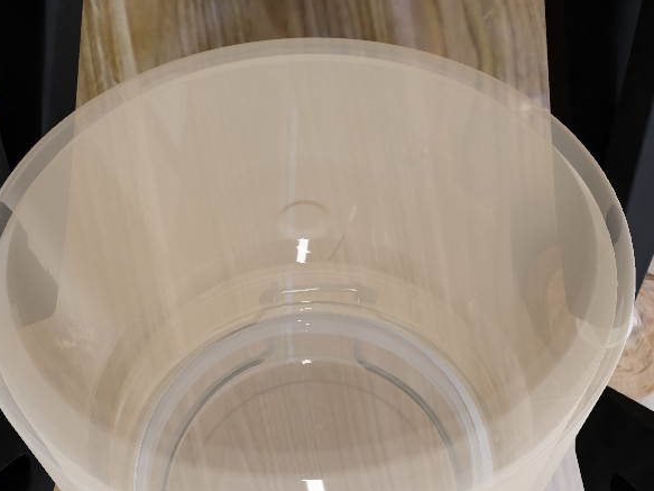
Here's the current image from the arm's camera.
Prompt: Estimate depth: the spot at pixel 251,10. Measure in centimeters.
Response: roughly 39.7 cm

Prompt: Estimate depth: the spot at pixel 12,82. Measure in centimeters.
Response: roughly 10.5 cm

Prompt: Estimate depth: the spot at pixel 617,128. Measure in centimeters.
Response: roughly 8.5 cm

Prompt: Estimate depth: the spot at pixel 627,454. Measure in centimeters.
Response: roughly 9.5 cm

Prompt: Estimate depth: the spot at pixel 632,20. Measure in centimeters.
Response: roughly 10.6 cm

Prompt: Estimate depth: the spot at pixel 385,41. Measure in centimeters.
Response: roughly 38.2 cm

